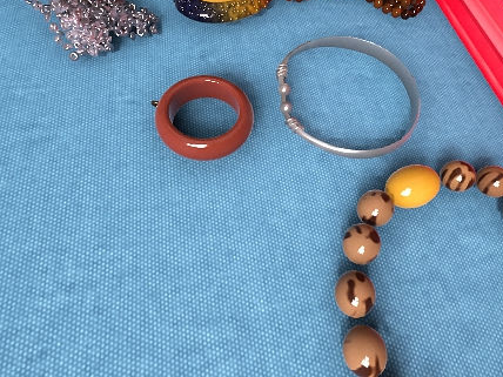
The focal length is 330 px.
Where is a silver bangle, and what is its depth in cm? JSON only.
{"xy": [394, 62], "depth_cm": 12.5}
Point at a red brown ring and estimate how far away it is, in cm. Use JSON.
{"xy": [228, 142], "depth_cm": 9.4}
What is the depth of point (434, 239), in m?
0.098
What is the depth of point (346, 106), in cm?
11.7
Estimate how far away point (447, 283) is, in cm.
9.2
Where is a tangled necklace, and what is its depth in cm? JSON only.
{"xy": [73, 0], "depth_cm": 10.1}
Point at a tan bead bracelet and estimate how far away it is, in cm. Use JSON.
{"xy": [357, 242], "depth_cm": 8.4}
